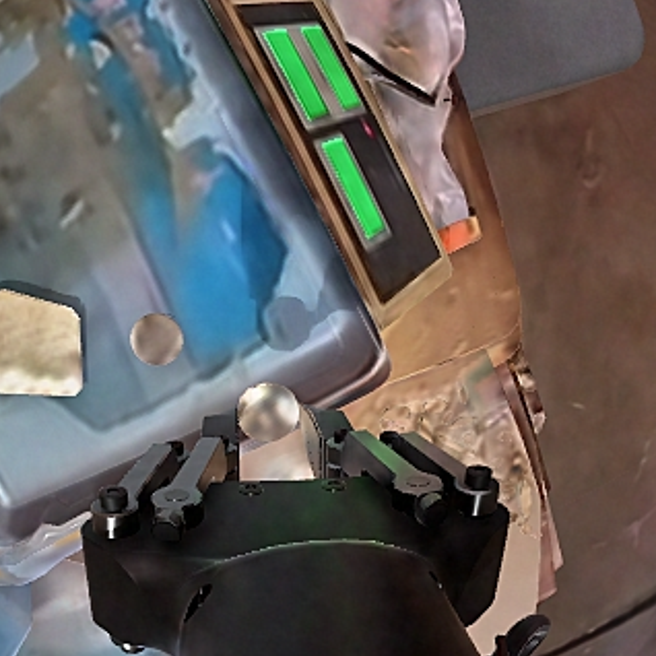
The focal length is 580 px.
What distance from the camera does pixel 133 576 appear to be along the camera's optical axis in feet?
0.33

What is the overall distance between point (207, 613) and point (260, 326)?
19.3cm

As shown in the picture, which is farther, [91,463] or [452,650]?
[91,463]

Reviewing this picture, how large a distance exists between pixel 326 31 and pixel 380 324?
183 mm

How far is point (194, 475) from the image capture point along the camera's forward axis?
0.13 metres

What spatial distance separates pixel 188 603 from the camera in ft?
0.30

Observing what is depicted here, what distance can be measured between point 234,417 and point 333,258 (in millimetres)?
97

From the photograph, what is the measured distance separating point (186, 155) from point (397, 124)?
183mm

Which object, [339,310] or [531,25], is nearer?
[339,310]

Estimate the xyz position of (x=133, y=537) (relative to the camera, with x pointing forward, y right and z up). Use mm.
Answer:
(108, -38, -44)

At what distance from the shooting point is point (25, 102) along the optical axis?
23.6 cm

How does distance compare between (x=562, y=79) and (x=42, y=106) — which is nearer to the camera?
(x=42, y=106)

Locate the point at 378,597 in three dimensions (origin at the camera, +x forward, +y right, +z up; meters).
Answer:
(0.076, 0.008, -0.038)

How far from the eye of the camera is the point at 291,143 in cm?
27.4

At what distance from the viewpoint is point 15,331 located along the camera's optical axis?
245 millimetres

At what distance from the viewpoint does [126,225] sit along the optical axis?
0.25m

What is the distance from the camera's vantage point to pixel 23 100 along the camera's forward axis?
23.6cm
